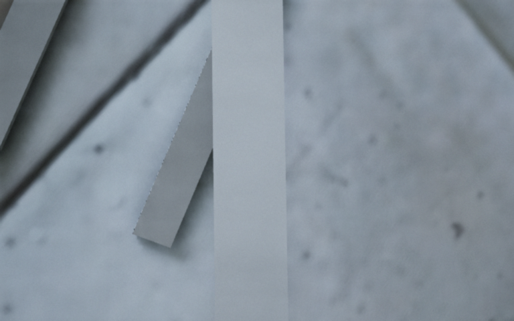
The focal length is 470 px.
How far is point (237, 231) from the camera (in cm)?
7.5
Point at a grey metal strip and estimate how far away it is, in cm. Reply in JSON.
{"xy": [251, 164], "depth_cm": 7.5}
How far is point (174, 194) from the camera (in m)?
0.134
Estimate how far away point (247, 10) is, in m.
0.076
